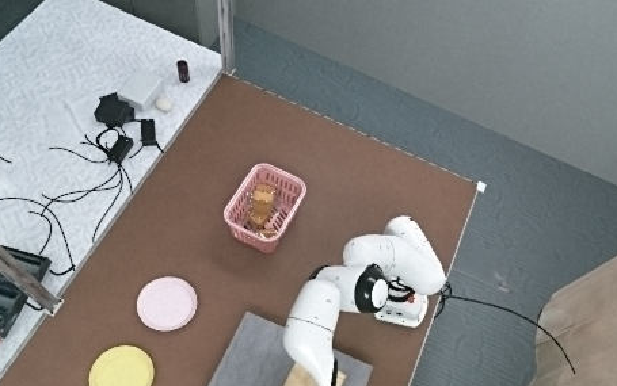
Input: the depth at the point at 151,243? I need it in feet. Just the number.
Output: 5.5
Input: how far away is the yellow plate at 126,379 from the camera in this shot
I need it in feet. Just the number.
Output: 4.7
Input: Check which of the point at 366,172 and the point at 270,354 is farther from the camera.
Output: point at 366,172
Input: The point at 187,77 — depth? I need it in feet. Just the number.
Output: 6.9
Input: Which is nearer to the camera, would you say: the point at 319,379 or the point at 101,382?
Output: point at 319,379
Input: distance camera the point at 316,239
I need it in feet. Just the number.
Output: 5.8
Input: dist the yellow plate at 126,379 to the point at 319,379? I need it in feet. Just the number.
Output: 2.5
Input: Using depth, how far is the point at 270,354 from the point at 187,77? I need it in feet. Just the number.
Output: 4.0
